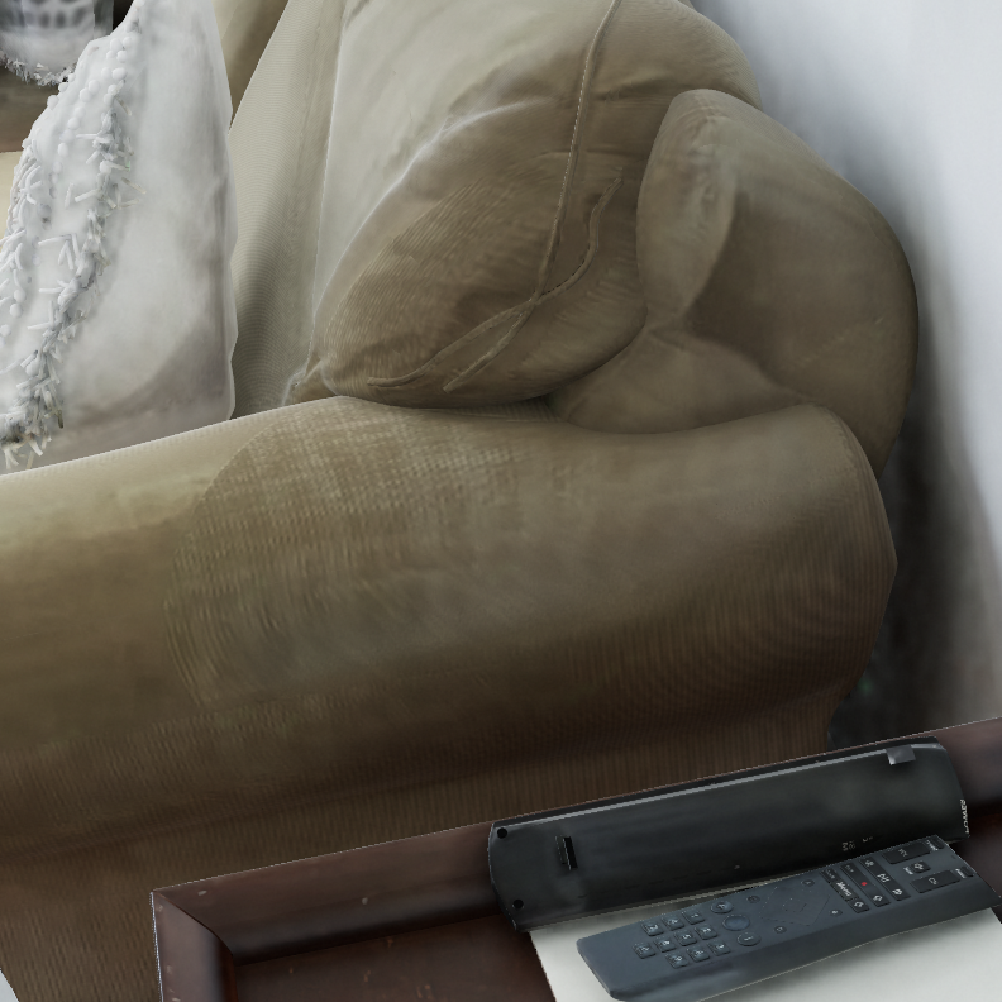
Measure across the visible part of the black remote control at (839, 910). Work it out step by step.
Actual size ≈ 17.0 cm
Edge pixels: (599, 981), (974, 871)
Size in the image = √((974 − 599)² + (981 − 871)²) = 391 px
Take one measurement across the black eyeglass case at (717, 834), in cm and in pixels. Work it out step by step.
Actual size ≈ 21.1 cm
Edge pixels: (491, 881), (959, 785)
Size in the image = √((959 − 491)² + (881 − 785)²) = 478 px
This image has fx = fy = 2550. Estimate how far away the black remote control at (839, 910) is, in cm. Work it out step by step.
Depth = focal length × actual size ÷ size in the image = 2550 × 17.0 ÷ 391 = 110.9 cm
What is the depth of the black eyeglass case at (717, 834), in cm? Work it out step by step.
Depth = focal length × actual size ÷ size in the image = 2550 × 21.1 ÷ 478 = 112.6 cm
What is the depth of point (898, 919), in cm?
107.1
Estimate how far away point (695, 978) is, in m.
1.052
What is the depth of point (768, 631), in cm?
140.2
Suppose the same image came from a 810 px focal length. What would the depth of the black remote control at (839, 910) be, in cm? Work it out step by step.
Depth = focal length × actual size ÷ size in the image = 810 × 17.0 ÷ 391 = 35.2 cm
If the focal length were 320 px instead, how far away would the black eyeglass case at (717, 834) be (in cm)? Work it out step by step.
Depth = focal length × actual size ÷ size in the image = 320 × 21.1 ÷ 478 = 14.1 cm
